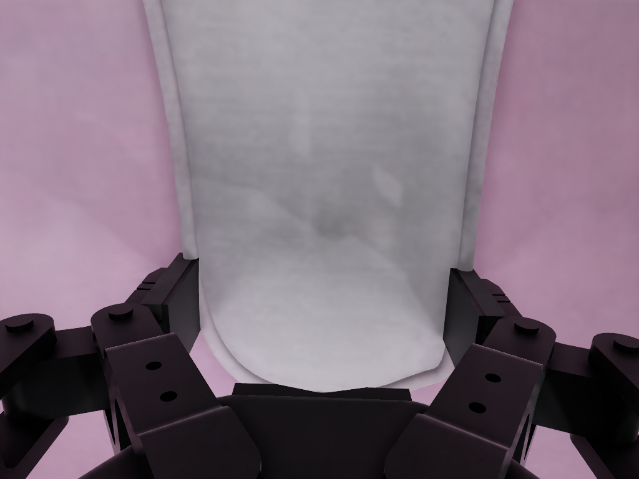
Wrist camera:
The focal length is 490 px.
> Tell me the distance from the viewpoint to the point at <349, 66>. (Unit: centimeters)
12.6
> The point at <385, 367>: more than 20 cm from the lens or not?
No
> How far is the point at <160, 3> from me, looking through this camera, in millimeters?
122
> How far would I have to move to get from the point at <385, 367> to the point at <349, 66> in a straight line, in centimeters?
8.6
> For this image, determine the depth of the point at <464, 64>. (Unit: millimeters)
126
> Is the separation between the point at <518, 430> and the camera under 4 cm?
No
